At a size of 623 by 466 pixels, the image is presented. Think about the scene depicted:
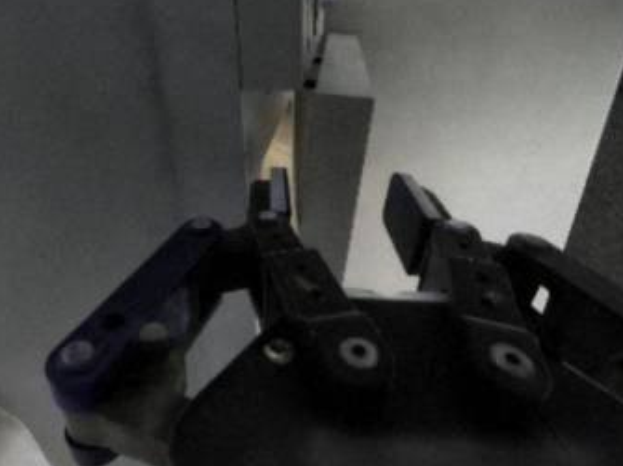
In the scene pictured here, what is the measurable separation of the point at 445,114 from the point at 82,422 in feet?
1.399

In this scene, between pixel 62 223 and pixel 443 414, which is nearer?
pixel 443 414

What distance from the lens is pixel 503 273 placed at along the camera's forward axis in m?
0.100

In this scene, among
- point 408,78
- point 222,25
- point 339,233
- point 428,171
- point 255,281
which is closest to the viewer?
point 255,281

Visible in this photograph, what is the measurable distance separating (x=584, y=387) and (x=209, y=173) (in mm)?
165

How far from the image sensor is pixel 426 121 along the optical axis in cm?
43.7

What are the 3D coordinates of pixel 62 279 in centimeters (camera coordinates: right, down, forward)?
(-15.4, 2.8, 24.3)

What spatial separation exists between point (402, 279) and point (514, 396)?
1.564 ft

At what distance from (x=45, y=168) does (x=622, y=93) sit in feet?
3.623

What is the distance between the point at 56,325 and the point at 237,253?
8.66 inches

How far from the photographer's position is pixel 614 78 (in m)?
0.410

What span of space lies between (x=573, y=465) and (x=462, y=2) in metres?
0.402

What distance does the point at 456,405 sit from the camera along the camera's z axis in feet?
0.252

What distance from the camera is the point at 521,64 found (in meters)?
0.406

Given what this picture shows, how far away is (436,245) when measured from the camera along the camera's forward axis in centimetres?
12.0

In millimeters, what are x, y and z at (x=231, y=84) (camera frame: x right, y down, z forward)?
(-36, -66, 180)

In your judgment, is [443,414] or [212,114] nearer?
[443,414]

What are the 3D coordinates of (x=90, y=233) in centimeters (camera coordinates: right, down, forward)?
(-12.6, 0.0, 22.4)

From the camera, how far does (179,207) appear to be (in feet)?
0.700

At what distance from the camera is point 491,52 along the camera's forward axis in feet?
1.317

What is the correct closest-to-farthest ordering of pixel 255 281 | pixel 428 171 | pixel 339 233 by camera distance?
pixel 255 281, pixel 339 233, pixel 428 171

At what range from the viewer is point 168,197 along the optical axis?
0.687ft

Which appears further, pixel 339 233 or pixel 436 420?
pixel 339 233
